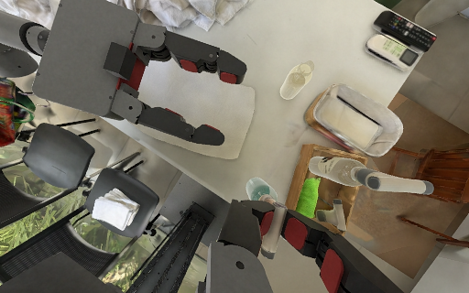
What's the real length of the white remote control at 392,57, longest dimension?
Approx. 0.152 m
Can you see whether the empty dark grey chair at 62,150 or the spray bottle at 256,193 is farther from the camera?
The empty dark grey chair
